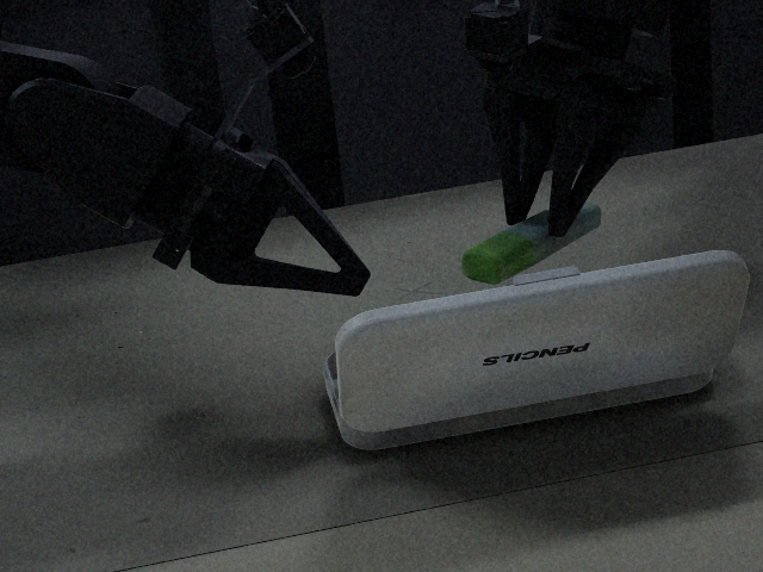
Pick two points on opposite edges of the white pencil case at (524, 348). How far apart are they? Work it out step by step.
Actual size ≈ 20.8 cm
Edge pixels: (325, 385), (743, 308)
Size in the image = √((743 − 325)² + (385 − 308)²) = 425 px
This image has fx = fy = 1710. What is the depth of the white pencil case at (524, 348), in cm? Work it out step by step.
Distance = focal length × actual size ÷ size in the image = 1710 × 20.8 ÷ 425 = 83.7 cm
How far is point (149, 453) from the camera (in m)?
0.895
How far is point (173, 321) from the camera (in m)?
1.040
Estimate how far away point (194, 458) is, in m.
0.886
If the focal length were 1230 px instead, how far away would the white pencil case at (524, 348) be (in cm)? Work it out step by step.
Distance = focal length × actual size ÷ size in the image = 1230 × 20.8 ÷ 425 = 60.2 cm
